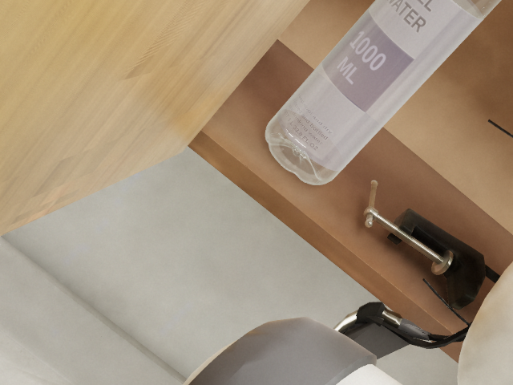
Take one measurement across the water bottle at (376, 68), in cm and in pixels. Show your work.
Actual size ≈ 7.1 cm
Edge pixels: (343, 37), (408, 99)
Size in the image = sqrt((408 - 343)^2 + (99 - 37)^2) = 90 px
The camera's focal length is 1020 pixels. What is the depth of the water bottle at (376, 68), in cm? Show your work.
Distance from the camera = focal length * actual size / size in the image = 1020 * 7.1 / 90 = 80.5 cm
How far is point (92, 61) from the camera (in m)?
0.451
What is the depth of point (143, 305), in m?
1.241
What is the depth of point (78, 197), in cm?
62.6
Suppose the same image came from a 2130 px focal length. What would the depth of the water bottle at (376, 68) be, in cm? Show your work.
Distance from the camera = focal length * actual size / size in the image = 2130 * 7.1 / 90 = 168.0 cm
